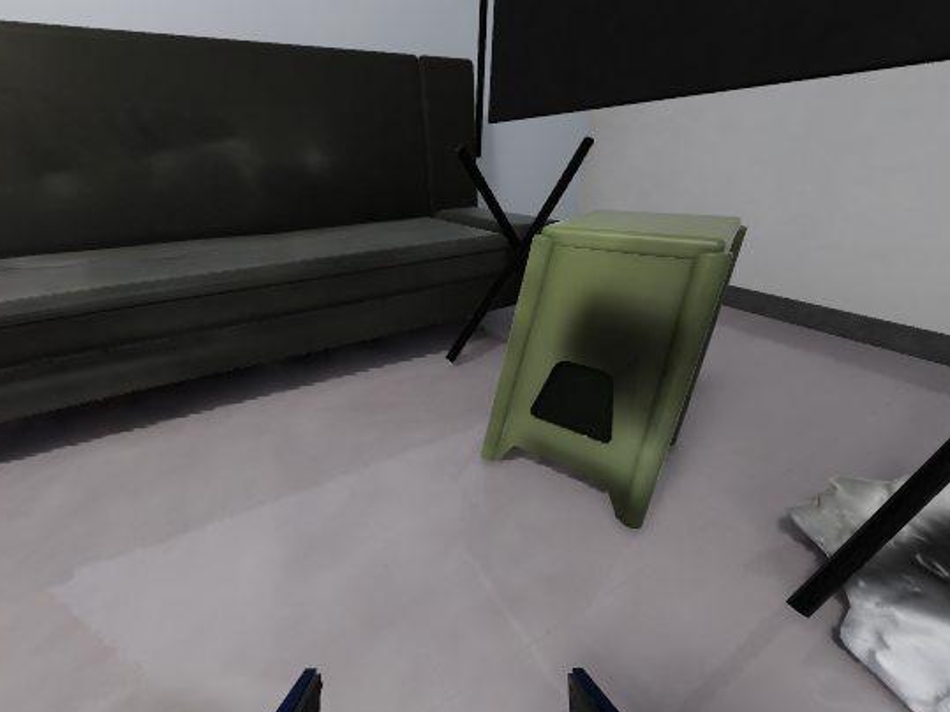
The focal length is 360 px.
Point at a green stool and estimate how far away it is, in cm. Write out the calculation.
Position in the image: (578, 400)
Edge pixels: (564, 466), (647, 211)
Size in pixels = sqrt((647 - 564)^2 + (466 - 211)^2) = 268 px
Actual size ≈ 43.3 cm
Depth = focal length * actual size / size in pixels = 360 * 43.3 / 268 = 58.2 cm
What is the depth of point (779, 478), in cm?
72.3
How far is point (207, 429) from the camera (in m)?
0.909
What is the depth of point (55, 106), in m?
0.905
